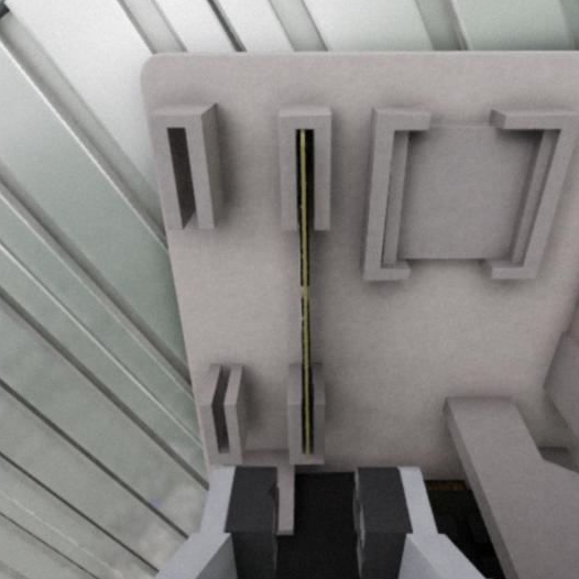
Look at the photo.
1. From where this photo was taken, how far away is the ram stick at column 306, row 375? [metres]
0.160 metres
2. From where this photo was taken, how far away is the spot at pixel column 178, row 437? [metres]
0.231 metres
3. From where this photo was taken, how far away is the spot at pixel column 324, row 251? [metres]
0.169 metres
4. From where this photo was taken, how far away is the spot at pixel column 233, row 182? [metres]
0.156 metres
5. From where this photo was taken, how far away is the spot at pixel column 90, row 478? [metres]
0.249 metres
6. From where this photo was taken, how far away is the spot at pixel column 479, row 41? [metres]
0.136 metres
